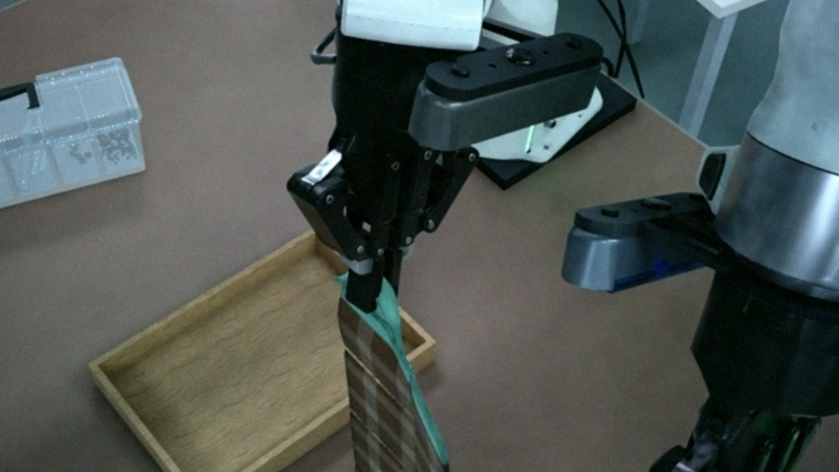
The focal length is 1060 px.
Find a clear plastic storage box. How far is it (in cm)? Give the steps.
Pixel: (65, 132)
Edge pixels: (5, 88), (33, 199)
Size in pixels = √((33 - 5)² + (199 - 88)²) = 114 px
Physical size ≈ 14.6 cm
Distance from the camera = focal length · physical size / size in pixels = 1060 · 14.6 / 114 = 135.8 cm
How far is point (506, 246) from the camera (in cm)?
137.1
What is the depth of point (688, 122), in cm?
204.5
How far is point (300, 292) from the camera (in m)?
1.312
